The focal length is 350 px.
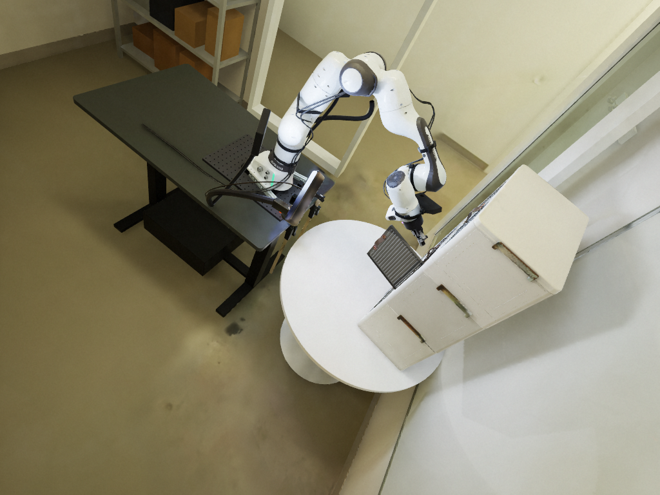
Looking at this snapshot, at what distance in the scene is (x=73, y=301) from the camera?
1.879 m

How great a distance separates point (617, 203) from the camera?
1.227 metres

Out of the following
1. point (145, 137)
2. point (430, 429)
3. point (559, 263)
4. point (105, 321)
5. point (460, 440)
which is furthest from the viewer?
point (105, 321)

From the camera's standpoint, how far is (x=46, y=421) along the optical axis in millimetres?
1581

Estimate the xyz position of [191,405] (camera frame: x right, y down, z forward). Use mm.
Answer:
(-727, 833, 1818)

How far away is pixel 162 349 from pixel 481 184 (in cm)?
233.3

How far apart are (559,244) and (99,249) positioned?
232.3 cm

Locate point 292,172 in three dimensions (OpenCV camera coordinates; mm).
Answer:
(-166, -330, 1519)

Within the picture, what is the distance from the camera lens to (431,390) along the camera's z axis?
156.2cm

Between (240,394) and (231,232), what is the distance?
3.114 feet

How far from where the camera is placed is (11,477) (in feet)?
4.749

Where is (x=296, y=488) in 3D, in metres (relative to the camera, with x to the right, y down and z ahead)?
(-0.175, 1.248, 1.787)

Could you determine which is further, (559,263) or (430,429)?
(430,429)

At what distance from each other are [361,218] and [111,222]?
73.63 inches

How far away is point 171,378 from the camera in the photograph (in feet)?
6.075

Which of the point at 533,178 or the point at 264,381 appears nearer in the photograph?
the point at 533,178

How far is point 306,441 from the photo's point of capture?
6.305 feet

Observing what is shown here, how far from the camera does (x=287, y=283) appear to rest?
158.2 cm

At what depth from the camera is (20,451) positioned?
1500mm

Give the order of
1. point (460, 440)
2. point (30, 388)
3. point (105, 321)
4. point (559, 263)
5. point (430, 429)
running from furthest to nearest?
point (105, 321)
point (30, 388)
point (430, 429)
point (460, 440)
point (559, 263)

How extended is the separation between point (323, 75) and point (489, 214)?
692 mm

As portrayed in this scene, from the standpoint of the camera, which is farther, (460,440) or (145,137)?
(145,137)

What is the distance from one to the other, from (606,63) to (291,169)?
1729mm
